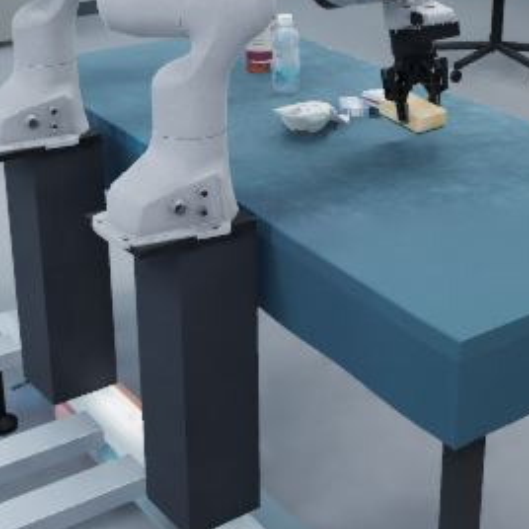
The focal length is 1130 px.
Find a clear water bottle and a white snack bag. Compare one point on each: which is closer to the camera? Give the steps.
Clear water bottle: at (287, 83), depth ≈ 235.7 cm
White snack bag: at (306, 117), depth ≈ 204.1 cm
Comparison: 204.1 < 235.7
Answer: white snack bag
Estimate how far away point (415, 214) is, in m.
1.761
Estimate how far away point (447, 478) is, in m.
1.541
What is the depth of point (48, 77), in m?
2.029
